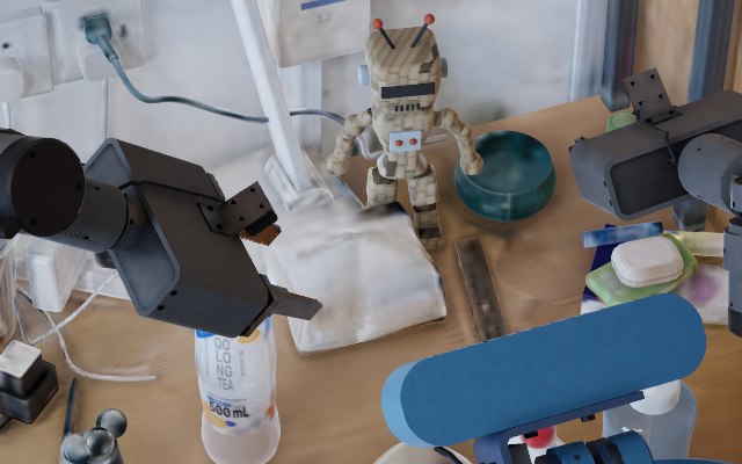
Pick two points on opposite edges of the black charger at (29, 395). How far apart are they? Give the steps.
Actual size: about 6.4 cm
Edge pixels: (29, 345), (29, 424)
Apparent size = 424 - 345 = 79 px
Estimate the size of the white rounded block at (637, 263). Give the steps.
Actual size: about 5.7 cm
Edge pixels: (613, 268), (680, 255)
Apparent size = sqrt((680 - 613)^2 + (268 - 255)^2) = 68 px
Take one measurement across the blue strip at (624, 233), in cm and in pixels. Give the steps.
Actual size: about 7.1 cm
Edge pixels: (582, 240), (662, 228)
Apparent size = sqrt((662 - 582)^2 + (240 - 228)^2) = 81 px
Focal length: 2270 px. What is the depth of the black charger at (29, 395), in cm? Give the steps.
Distance from the camera = focal length * actual size / apparent size = 2270 * 6.4 / 79 = 183.9 cm
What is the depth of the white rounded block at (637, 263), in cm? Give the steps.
Distance from the camera = focal length * actual size / apparent size = 2270 * 5.7 / 68 = 190.3 cm
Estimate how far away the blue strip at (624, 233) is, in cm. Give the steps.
Distance from the camera = focal length * actual size / apparent size = 2270 * 7.1 / 81 = 199.0 cm
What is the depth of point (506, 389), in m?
1.069
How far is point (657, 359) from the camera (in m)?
1.087
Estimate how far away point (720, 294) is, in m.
1.909
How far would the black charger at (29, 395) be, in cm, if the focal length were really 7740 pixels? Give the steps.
Distance from the camera = focal length * actual size / apparent size = 7740 * 6.4 / 79 = 627.0 cm
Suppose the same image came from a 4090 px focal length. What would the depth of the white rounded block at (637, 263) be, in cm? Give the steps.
Distance from the camera = focal length * actual size / apparent size = 4090 * 5.7 / 68 = 342.8 cm
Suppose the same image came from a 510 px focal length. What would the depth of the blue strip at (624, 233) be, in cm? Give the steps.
Distance from the camera = focal length * actual size / apparent size = 510 * 7.1 / 81 = 44.7 cm
